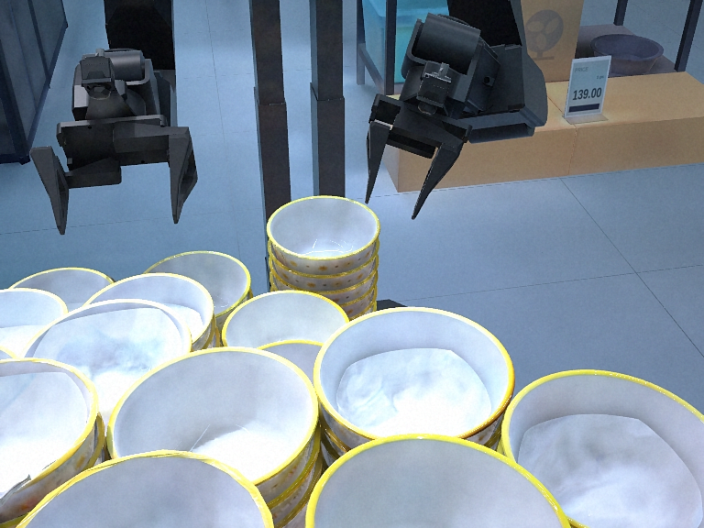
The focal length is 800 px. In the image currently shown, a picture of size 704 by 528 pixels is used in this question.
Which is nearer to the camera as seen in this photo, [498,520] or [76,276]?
[498,520]

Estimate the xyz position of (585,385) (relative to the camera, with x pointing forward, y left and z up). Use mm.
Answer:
(466, -135, -70)

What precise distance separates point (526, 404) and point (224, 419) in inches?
7.66

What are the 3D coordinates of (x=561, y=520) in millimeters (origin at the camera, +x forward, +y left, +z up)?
(365, -95, -117)

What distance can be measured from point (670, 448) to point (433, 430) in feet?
0.457

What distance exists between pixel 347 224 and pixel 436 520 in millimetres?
517

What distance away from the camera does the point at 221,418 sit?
1.704 feet

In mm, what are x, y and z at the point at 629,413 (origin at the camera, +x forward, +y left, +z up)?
(467, -161, -87)

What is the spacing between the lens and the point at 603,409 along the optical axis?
47.1 cm

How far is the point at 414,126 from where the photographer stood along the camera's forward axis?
0.793 m

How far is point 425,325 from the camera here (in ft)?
1.738

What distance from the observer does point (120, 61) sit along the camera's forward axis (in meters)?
0.805

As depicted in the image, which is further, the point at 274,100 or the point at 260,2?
the point at 274,100

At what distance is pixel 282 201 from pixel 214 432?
884mm

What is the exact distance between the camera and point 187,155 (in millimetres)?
754

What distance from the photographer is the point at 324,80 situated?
1.264 metres

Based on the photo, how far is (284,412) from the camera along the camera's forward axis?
1.649 feet

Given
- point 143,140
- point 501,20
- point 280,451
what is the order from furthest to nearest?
point 501,20, point 143,140, point 280,451

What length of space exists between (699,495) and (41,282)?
0.673m

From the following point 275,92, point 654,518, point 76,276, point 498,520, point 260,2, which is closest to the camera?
point 498,520

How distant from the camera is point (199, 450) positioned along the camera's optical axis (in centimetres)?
50.9

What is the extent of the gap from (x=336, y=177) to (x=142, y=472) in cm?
101.2

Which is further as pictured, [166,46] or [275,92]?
[275,92]
